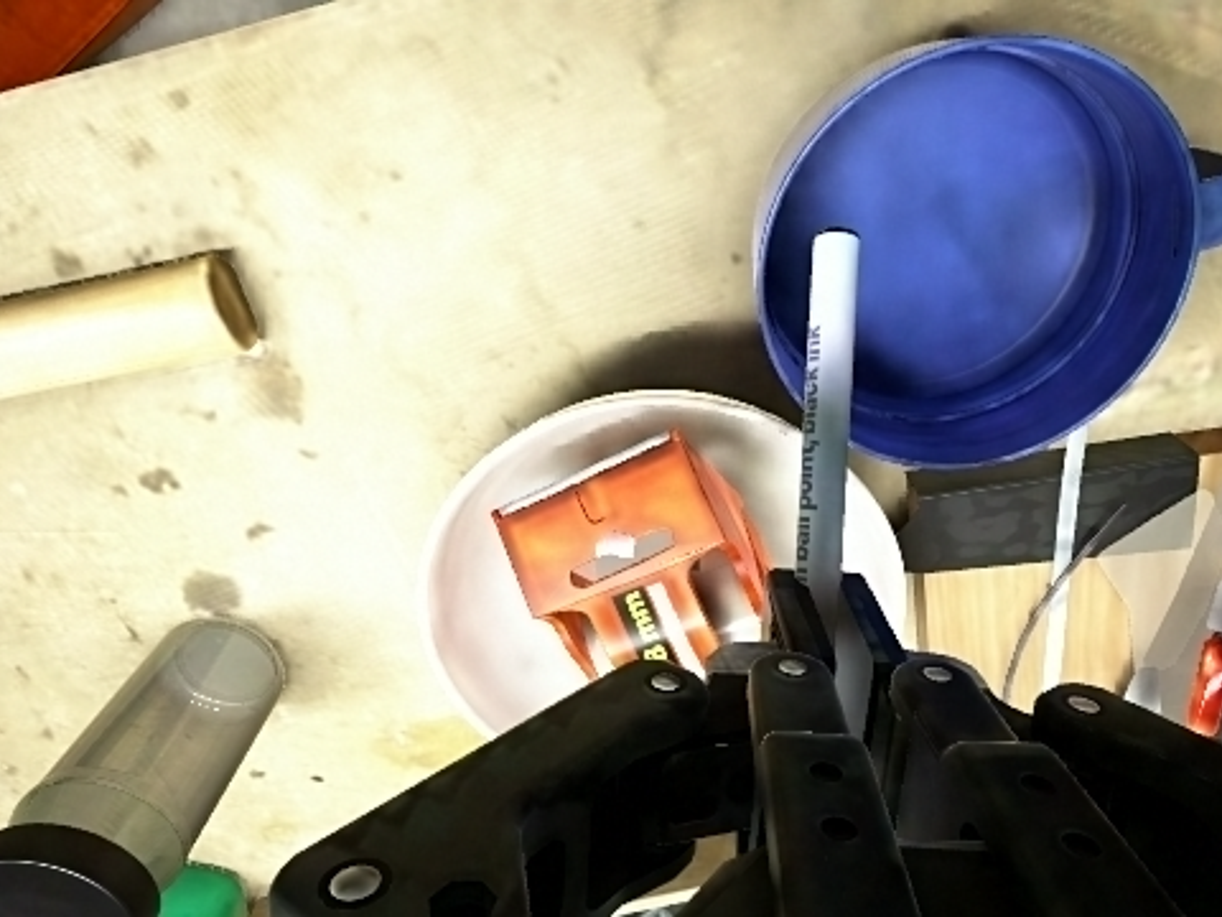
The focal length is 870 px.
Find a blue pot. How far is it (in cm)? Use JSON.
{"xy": [1042, 166], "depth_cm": 24.6}
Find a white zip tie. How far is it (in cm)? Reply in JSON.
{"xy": [1062, 523], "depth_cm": 27.7}
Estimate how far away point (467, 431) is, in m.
0.283
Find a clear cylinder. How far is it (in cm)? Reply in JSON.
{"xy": [197, 745], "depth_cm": 26.7}
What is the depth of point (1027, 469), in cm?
27.7
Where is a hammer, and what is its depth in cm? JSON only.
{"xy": [1, 332], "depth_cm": 24.7}
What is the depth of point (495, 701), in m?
0.279
